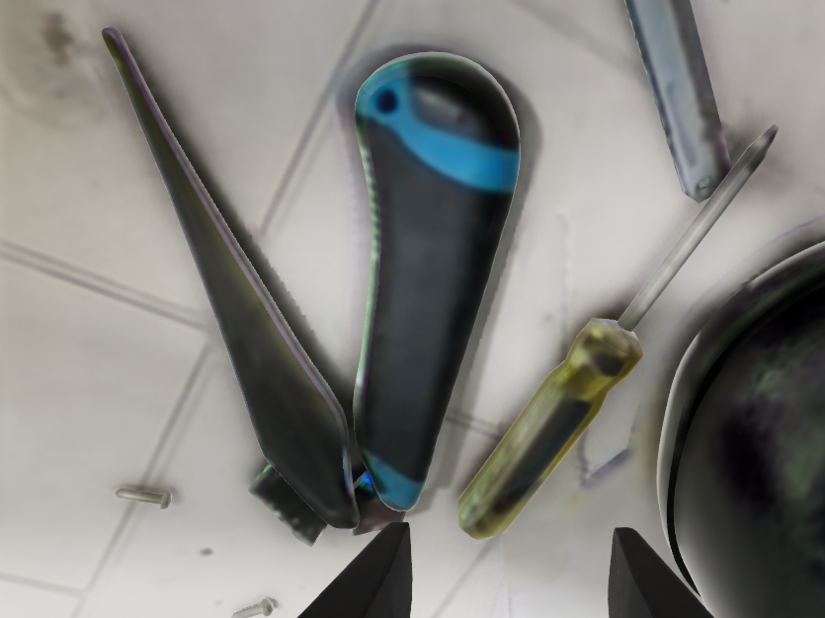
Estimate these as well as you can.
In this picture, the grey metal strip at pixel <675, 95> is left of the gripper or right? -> Right.
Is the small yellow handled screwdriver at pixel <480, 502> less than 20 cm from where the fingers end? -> Yes.
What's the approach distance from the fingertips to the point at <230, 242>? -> 9.4 cm.
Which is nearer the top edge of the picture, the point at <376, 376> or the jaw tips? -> The point at <376, 376>.
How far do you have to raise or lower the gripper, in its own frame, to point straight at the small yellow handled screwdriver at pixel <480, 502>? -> 7.9 cm down.
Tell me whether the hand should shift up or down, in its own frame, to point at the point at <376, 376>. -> Down.
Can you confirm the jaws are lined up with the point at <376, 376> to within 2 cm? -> No.
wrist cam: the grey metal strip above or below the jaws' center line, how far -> 4.9 cm up.
